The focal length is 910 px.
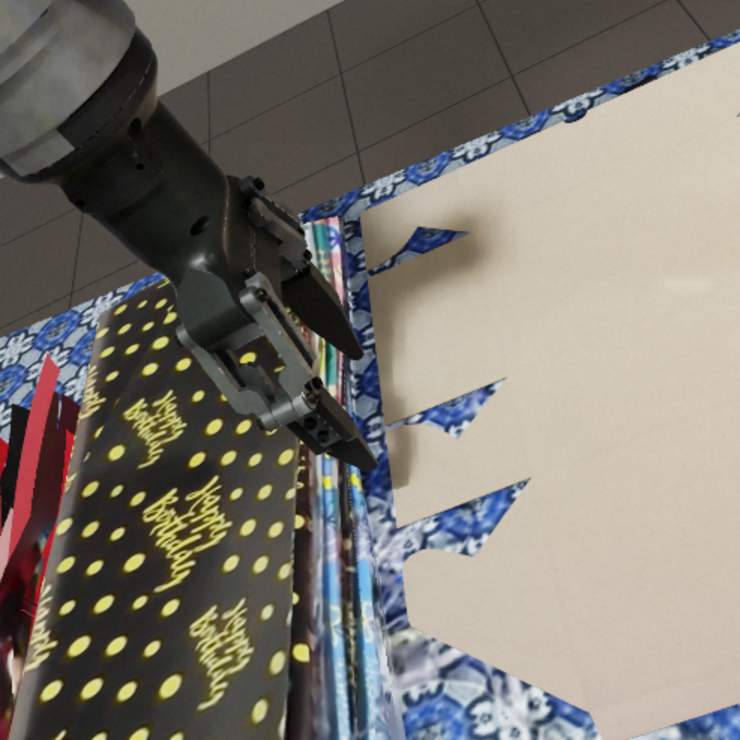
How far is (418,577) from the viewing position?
43.0 cm

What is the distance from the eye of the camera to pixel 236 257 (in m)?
0.388

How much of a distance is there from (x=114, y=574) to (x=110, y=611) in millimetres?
26

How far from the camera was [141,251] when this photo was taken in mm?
377

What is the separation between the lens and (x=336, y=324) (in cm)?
48.4

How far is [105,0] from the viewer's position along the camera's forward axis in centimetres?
33.1

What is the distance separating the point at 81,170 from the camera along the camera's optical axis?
13.52 inches

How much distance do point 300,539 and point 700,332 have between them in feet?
0.730

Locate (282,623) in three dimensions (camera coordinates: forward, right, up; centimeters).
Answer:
(37.6, -3.6, -10.6)

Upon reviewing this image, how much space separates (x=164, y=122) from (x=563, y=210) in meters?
0.275

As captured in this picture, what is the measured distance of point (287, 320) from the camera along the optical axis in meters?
0.386

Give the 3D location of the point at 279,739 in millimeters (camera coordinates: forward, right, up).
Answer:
(329, -33, -136)

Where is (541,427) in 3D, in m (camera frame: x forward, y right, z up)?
(0.455, 0.087, -0.029)

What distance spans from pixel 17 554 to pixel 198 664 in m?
0.186

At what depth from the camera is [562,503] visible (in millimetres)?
418

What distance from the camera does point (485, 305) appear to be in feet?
1.757

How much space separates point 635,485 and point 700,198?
0.636 feet

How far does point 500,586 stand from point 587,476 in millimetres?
68
